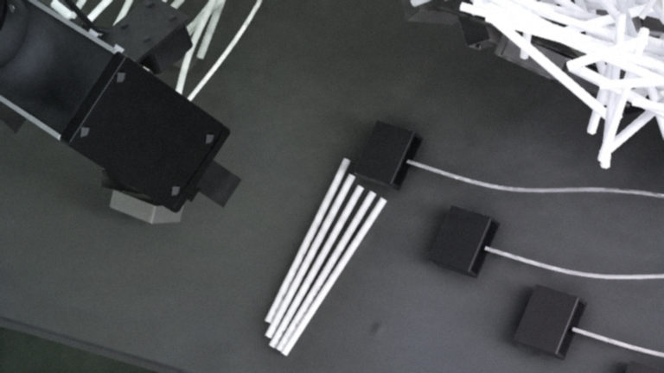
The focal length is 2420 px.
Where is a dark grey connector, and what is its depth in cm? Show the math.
Position in the image: (379, 157)
Opposite edges: (375, 182), (401, 126)
Size in pixels = √((401 - 375)² + (182 - 126)²) = 62 px
Real size ≈ 3.1 cm
Depth = focal length · real size / size in pixels = 2420 · 3.1 / 62 = 121.0 cm
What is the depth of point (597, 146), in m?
1.158
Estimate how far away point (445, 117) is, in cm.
120.9
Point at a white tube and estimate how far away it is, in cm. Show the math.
Position in the image: (288, 300)
Opposite edges: (268, 337), (352, 175)
Size in pixels = √((352 - 268)² + (337 - 175)²) = 182 px
Real size ≈ 9.2 cm
Depth = focal length · real size / size in pixels = 2420 · 9.2 / 182 = 122.3 cm
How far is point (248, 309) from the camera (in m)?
1.228
